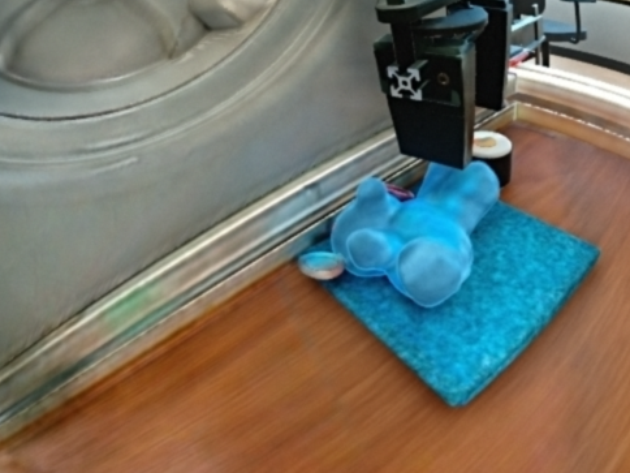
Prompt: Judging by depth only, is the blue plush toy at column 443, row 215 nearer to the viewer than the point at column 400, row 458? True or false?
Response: false

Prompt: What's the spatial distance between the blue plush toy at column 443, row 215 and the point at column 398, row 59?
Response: 0.069 meters

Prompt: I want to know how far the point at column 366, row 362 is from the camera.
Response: 0.131 meters

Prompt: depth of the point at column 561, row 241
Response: 0.138 meters

